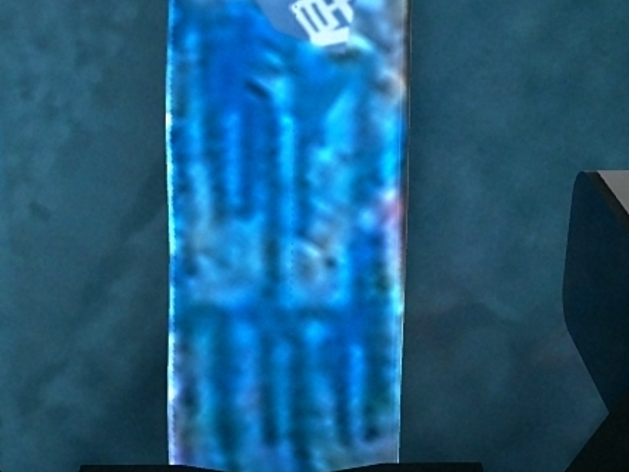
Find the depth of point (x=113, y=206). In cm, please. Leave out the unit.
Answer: 28.8
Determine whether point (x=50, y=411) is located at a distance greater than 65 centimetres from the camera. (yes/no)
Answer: no
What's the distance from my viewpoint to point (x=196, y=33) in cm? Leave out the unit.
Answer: 23.2
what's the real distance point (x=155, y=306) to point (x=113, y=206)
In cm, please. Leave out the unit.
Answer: 2.7
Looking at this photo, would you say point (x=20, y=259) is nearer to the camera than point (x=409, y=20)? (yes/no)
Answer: no
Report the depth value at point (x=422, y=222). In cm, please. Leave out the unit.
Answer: 29.1
